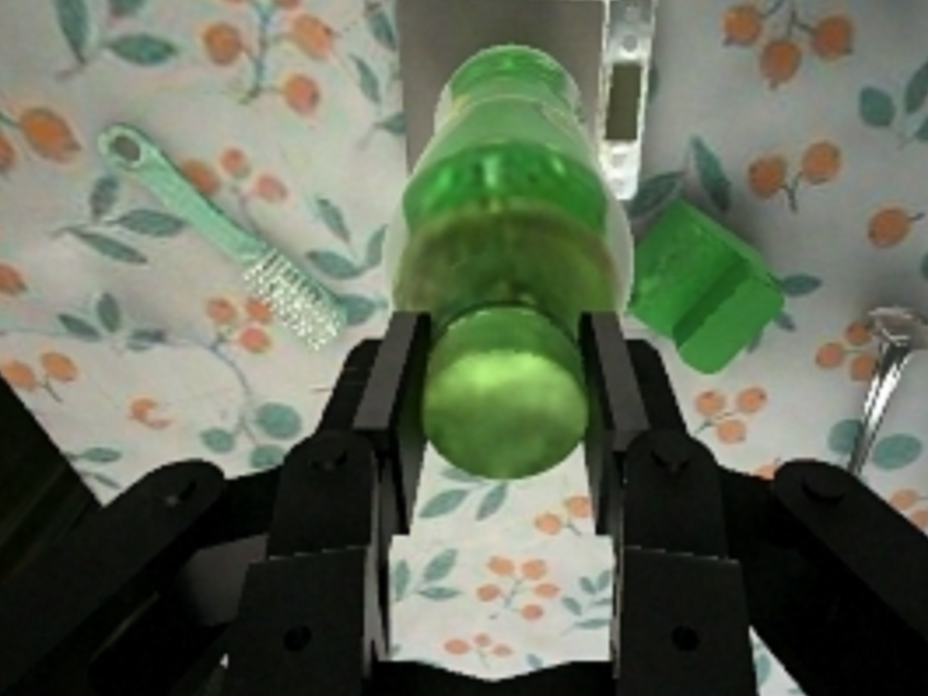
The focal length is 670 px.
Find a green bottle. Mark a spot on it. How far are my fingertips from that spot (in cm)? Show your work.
Where the fingertips would meet: pixel (505, 371), depth ≈ 12.9 cm
Green bottle: pixel (537, 201), depth ≈ 14.1 cm
Ahead = object depth − fingertip depth = 14.1 − 12.9 = 1.2 cm
Right of the fingertips ≈ 0.7 cm
Down from the fingertips ≈ -3.4 cm
Distance = √(ahead² + right² + down²) = √(1.2² + 0.7² + (-3.4)²) = 3.7 cm
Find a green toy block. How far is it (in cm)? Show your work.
Location: (709, 313)
Edge pixels: (644, 236), (752, 336)
Size in the image = √((752 − 644)² + (336 − 236)²) = 147 px
Actual size ≈ 7.9 cm
Distance from the camera = focal length × actual size ÷ size in the image = 670 × 7.9 ÷ 147 = 36.0 cm
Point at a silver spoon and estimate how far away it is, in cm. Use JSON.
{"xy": [912, 327], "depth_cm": 39.7}
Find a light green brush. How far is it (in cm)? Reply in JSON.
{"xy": [309, 295], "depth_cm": 39.6}
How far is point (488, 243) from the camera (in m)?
0.134
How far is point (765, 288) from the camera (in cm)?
33.7
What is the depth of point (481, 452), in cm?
12.1
